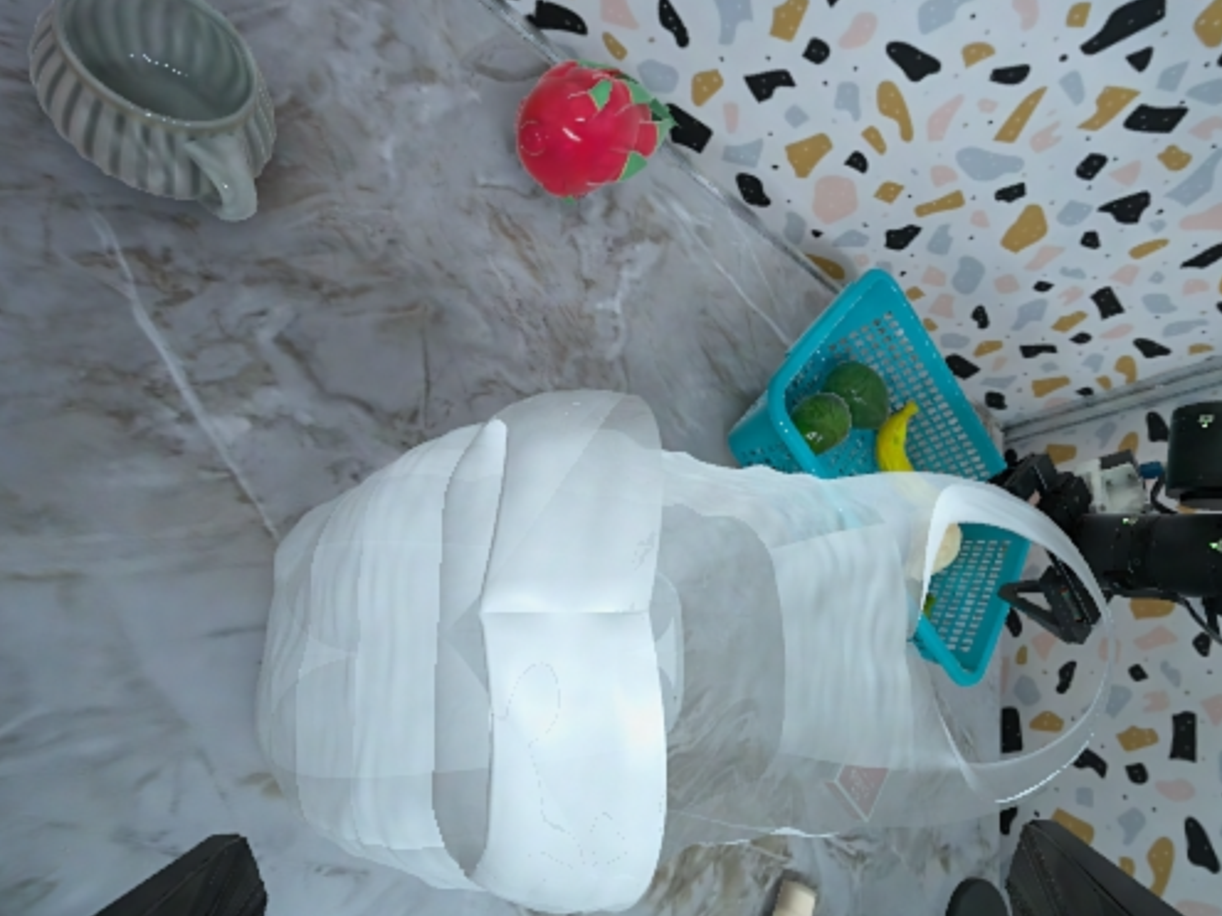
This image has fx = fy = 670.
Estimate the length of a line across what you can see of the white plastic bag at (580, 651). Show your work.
True span: about 37.4 cm
Opposite edges: (274, 581), (1070, 764)
Span in the image = sqrt((1070 - 274)^2 + (764 - 581)^2) = 817 px
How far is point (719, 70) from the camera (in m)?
0.630
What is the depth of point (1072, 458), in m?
0.965
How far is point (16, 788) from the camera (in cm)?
31.1
